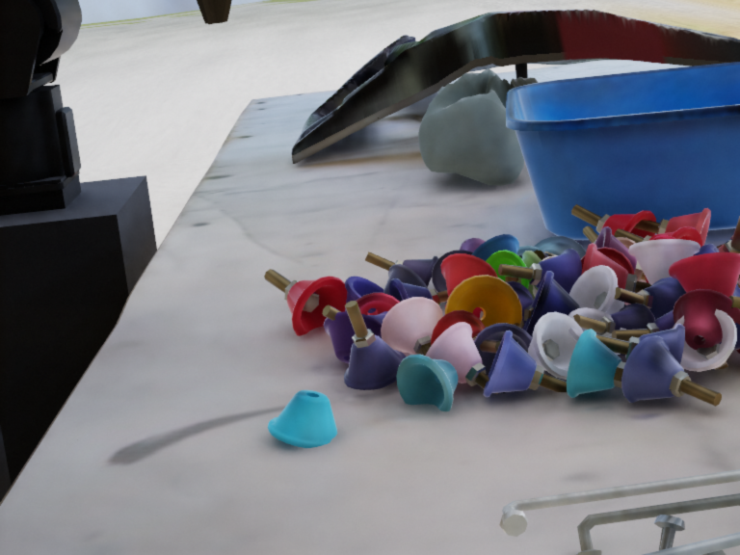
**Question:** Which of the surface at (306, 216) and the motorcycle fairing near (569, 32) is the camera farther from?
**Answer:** The motorcycle fairing near (569, 32)

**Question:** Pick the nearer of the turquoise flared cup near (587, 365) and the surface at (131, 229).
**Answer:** The turquoise flared cup near (587, 365)

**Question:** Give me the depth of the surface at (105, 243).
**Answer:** 851 millimeters

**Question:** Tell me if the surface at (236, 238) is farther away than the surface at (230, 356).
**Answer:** Yes

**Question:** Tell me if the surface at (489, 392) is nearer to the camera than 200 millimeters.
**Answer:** No

